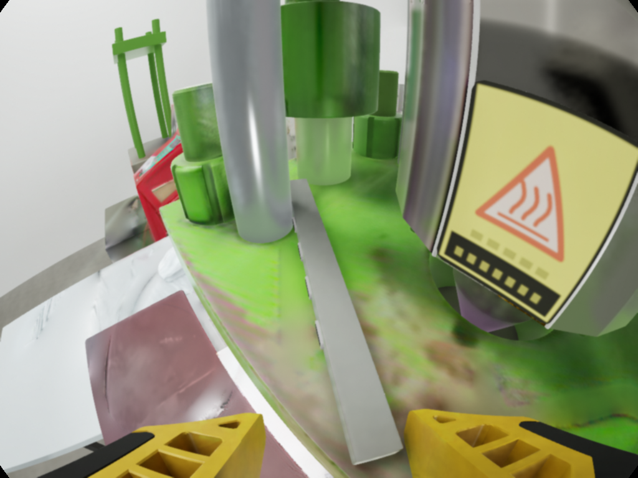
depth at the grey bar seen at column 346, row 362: 8.6 cm
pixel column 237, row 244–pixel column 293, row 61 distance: 12.3 cm
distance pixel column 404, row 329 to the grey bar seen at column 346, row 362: 3.7 cm
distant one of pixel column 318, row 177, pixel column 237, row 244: Pixel column 318, row 177
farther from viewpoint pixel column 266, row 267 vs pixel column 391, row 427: Pixel column 266, row 267
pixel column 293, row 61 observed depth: 14.7 cm
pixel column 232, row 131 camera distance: 12.0 cm
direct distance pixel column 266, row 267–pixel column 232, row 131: 7.3 cm
